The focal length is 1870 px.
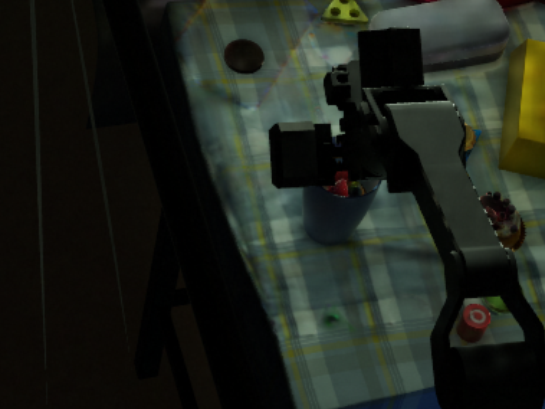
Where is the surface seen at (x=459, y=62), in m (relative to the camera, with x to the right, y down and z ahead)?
(0.208, -0.158, 2.080)

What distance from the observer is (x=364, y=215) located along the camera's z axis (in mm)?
1898

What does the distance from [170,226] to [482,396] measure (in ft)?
2.393

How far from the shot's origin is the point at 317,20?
6.899 feet

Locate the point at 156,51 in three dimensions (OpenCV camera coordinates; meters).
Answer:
(-0.135, -0.177, 2.155)

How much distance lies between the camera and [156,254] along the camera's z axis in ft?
8.072

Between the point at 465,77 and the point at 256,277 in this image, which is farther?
the point at 465,77

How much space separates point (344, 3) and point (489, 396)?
0.782m

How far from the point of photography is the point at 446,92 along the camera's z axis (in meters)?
1.651

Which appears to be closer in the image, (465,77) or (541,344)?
(541,344)

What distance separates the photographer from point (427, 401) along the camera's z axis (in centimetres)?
188.3

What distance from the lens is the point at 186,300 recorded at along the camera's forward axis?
256.3 cm

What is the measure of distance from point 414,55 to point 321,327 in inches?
13.41

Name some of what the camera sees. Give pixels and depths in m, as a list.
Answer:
- gold bar (524, 138): 1.996 m
- dark brown disc (248, 56): 2.053 m
- blue cup (328, 222): 1.887 m

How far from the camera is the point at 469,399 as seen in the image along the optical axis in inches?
56.63

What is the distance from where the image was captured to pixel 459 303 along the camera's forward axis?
1.454 metres

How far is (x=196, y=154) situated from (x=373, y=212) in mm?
200

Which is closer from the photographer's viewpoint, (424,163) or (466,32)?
(424,163)
